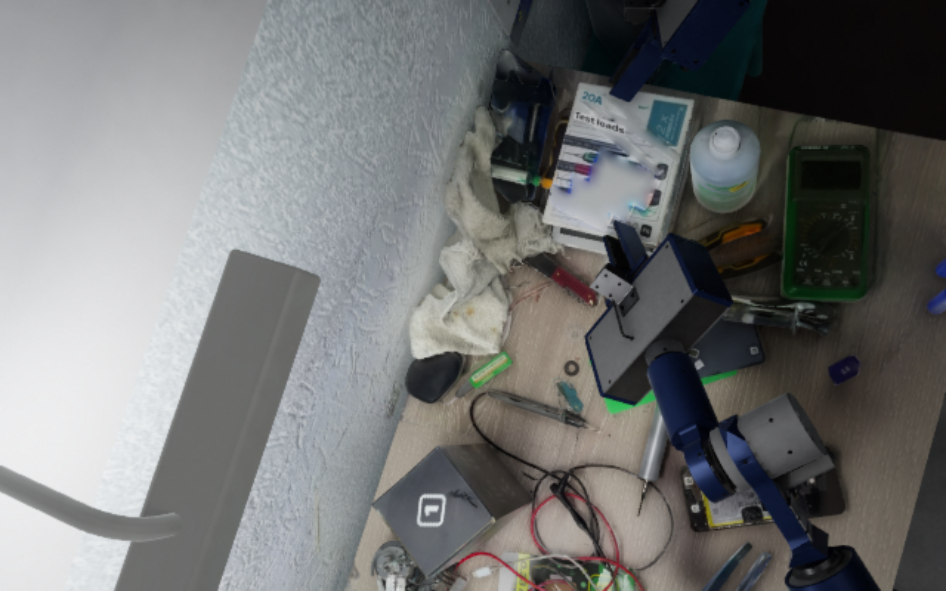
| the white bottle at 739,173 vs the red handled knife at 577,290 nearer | The white bottle. |
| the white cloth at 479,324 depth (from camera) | 95.4 cm. |
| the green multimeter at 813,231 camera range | 85.5 cm. |
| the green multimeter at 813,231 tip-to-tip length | 17.7 cm. |
